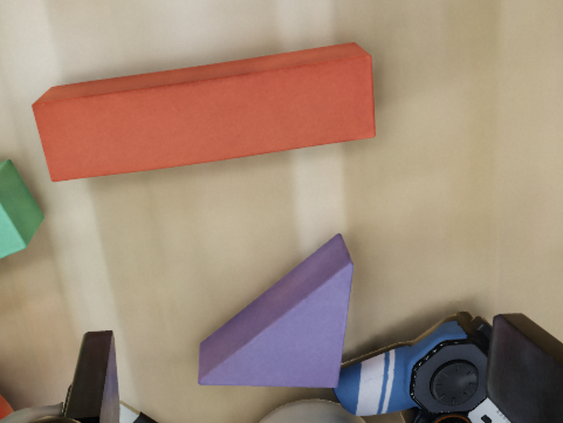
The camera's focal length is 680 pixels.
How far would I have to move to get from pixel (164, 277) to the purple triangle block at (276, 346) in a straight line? 7.4 cm
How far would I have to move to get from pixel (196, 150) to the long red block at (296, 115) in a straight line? 4.7 cm
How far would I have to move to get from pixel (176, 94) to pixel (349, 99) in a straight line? 7.5 cm
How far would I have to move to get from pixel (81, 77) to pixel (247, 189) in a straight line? 10.0 cm
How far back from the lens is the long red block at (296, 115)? 30.2 cm
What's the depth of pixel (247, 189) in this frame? 35.4 cm
